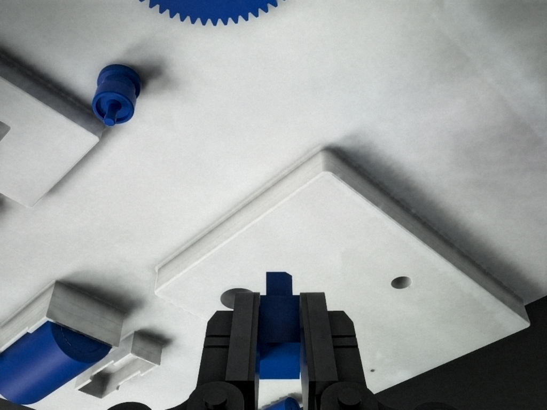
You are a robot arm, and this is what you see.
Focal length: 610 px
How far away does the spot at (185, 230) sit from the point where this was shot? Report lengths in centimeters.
approx. 26.2 cm
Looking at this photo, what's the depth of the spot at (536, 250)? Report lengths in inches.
approx. 10.8 in
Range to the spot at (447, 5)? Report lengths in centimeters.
approx. 18.8 cm
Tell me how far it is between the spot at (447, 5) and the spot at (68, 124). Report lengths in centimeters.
approx. 13.0 cm
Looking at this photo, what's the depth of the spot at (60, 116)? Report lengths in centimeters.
approx. 20.6 cm
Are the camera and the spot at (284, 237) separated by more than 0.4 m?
no
